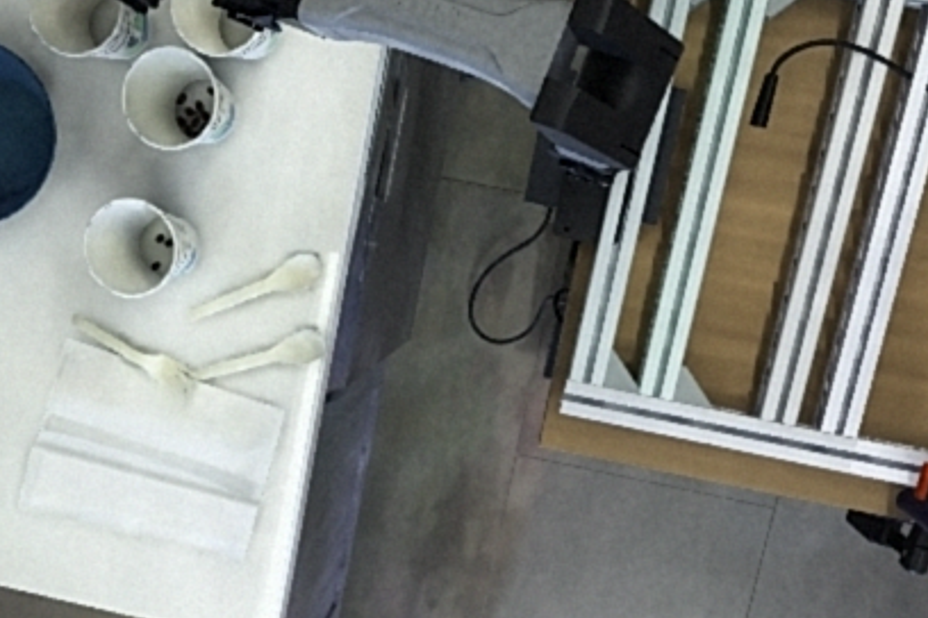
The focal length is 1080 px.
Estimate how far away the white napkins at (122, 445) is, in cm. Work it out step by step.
Physical size ≈ 24.8 cm
Edge pixels: (41, 423), (266, 485)
Size in the image = √((266 − 41)² + (485 − 423)²) = 233 px
Depth = focal length × physical size ÷ size in the image = 1080 × 24.8 ÷ 233 = 115.0 cm
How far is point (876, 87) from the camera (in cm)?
105.9
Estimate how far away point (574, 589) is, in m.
1.964
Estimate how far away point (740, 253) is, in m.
1.134
